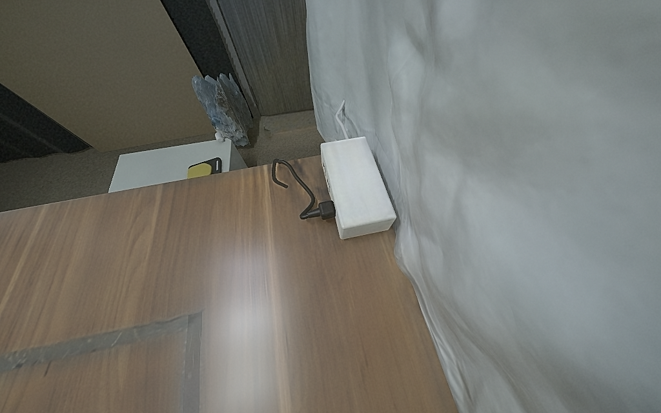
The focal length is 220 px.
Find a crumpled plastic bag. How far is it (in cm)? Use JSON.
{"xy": [215, 97], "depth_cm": 116.5}
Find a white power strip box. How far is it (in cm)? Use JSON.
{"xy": [350, 166], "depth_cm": 30.1}
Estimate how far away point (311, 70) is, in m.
0.444
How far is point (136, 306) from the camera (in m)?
0.271
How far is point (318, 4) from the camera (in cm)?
33.1
